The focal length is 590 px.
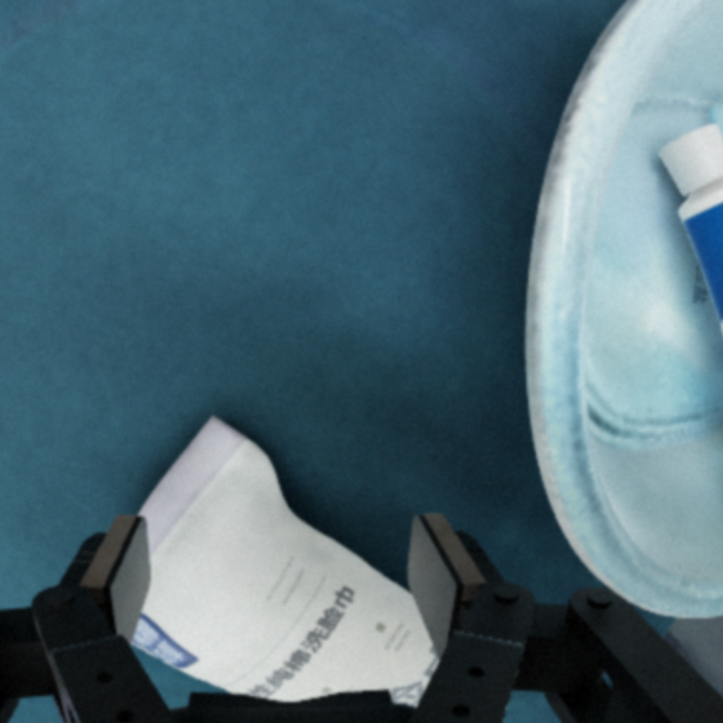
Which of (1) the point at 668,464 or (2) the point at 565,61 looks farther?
(1) the point at 668,464

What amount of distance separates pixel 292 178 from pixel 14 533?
0.643ft

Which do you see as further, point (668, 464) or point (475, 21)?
point (668, 464)

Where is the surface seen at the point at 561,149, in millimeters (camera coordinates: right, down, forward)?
(56, -56, 148)

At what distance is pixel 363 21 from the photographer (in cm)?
20.0

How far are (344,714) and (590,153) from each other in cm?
14.2

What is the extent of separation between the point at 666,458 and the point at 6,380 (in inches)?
11.86

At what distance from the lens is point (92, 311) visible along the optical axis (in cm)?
20.9

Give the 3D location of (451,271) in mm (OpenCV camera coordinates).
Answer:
(36, -35, 231)

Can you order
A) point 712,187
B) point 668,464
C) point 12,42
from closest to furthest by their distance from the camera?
point 12,42
point 712,187
point 668,464

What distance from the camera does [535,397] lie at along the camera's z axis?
0.541ft

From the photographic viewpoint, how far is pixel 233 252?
21.4cm

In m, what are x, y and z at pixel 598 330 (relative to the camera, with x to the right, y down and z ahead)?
(0.104, -0.013, 0.245)

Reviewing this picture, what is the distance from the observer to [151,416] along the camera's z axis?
0.224m

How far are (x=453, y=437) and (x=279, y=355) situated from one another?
0.082 m

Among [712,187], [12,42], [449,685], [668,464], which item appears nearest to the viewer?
[449,685]

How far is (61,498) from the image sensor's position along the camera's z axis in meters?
0.226

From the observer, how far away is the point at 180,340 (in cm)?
21.8

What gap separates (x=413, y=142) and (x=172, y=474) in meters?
0.159

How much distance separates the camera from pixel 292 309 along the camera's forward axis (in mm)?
223

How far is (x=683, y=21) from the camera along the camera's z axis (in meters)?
0.142

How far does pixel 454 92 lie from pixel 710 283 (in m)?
0.129
